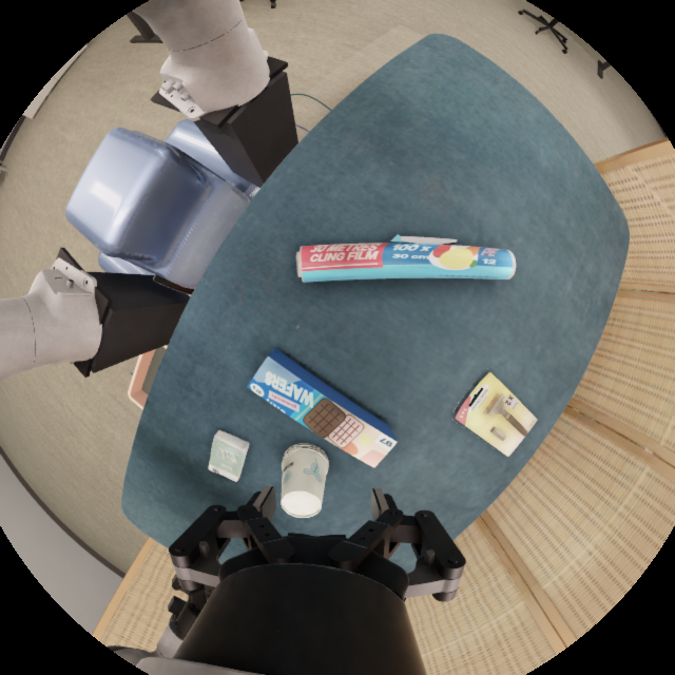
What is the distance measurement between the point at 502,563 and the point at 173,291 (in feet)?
4.088

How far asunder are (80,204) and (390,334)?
1.910 ft

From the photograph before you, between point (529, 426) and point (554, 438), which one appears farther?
point (554, 438)

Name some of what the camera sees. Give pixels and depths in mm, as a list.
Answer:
- white paper cup (299,466): 331 mm
- yellow razor package (514,423): 378 mm

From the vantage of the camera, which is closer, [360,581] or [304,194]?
[360,581]

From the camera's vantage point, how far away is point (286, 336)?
14.01 inches

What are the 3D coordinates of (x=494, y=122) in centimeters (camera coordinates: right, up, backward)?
(28.2, 38.7, -30.9)

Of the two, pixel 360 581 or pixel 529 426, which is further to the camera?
pixel 529 426

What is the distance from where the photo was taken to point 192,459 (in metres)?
0.382

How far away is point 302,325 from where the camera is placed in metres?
0.354

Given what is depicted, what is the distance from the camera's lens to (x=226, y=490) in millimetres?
395

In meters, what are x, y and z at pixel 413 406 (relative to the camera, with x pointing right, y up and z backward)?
(0.116, -0.104, -0.382)

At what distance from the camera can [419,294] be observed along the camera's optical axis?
35.5 centimetres

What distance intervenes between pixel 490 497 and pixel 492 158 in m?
0.654

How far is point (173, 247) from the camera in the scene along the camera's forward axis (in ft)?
1.509

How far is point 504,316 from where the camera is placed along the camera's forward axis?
1.203ft

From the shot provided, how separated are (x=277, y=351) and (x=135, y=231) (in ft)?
1.051

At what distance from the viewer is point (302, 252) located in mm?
298
